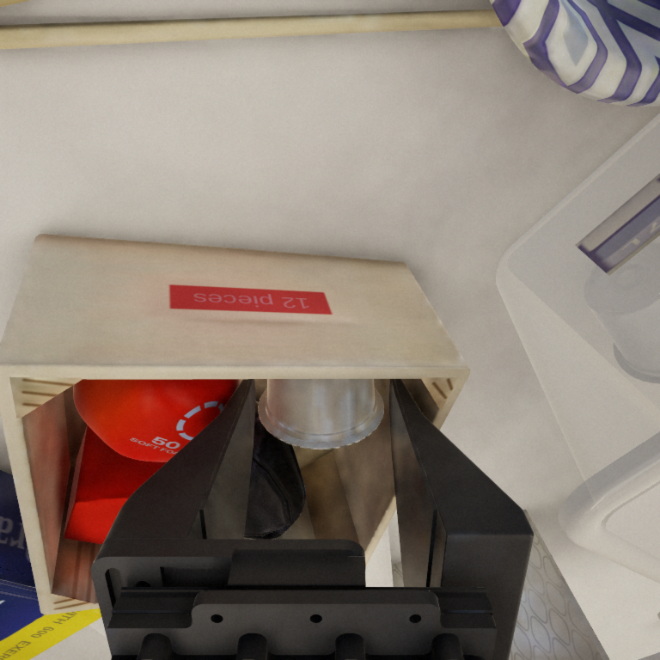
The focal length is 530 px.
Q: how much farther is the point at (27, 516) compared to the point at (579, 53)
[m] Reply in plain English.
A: Just about 0.030 metres.
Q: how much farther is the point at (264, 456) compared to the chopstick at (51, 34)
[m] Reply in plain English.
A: Just about 0.085 metres.
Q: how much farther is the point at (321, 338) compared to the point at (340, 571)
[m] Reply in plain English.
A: Just about 0.047 metres.
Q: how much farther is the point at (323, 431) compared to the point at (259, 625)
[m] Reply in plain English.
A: Just about 0.083 metres.
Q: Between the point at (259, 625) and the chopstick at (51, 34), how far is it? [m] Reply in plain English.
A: ~0.147 metres
